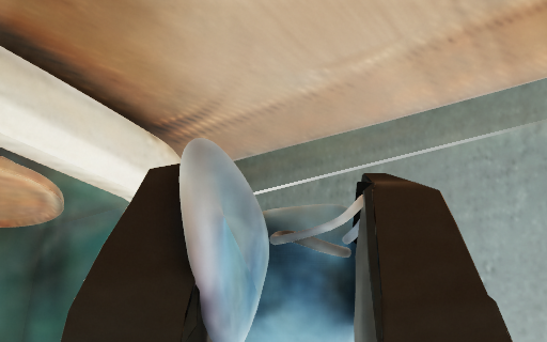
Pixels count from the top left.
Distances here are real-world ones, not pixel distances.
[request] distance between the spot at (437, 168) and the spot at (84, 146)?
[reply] 5.9 inches
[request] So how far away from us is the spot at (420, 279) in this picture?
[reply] 3.2 inches
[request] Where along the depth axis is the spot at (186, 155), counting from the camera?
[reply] 3.4 inches
